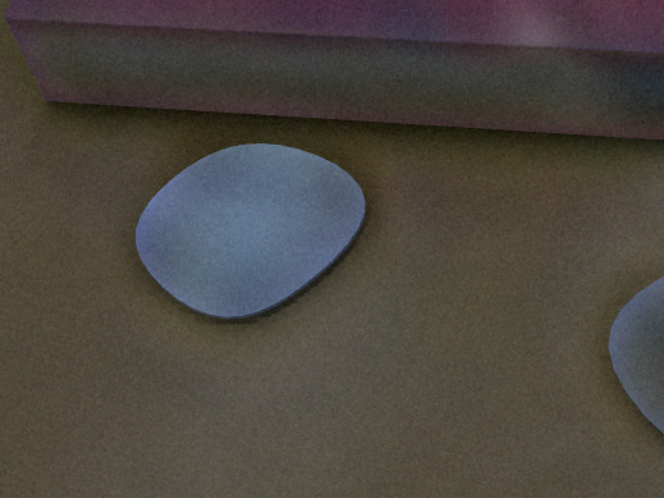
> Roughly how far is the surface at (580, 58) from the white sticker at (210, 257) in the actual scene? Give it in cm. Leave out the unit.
6.8
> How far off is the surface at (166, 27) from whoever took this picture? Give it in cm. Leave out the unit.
53.5
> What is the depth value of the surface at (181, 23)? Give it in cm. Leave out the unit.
53.4
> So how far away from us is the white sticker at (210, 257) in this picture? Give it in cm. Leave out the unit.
52.7
